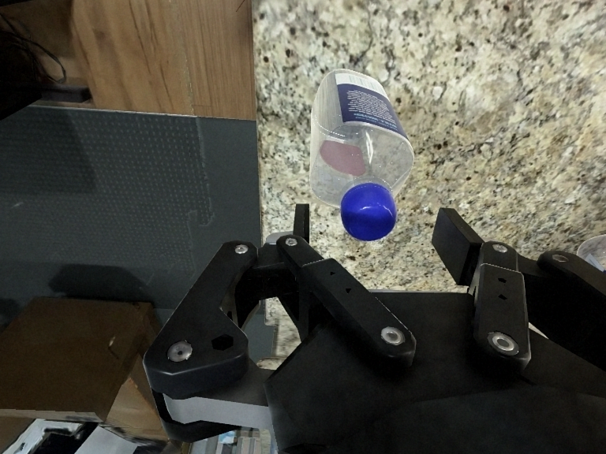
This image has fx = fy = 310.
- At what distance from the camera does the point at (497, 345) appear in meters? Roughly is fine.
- About 0.07 m from the camera.
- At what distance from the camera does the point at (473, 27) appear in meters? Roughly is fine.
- About 0.26 m from the camera.
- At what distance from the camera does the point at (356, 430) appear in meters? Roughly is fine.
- About 0.06 m from the camera.
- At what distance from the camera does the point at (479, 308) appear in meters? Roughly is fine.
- About 0.08 m from the camera.
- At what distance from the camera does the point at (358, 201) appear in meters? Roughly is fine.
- About 0.17 m from the camera.
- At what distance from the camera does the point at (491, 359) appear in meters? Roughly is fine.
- About 0.07 m from the camera.
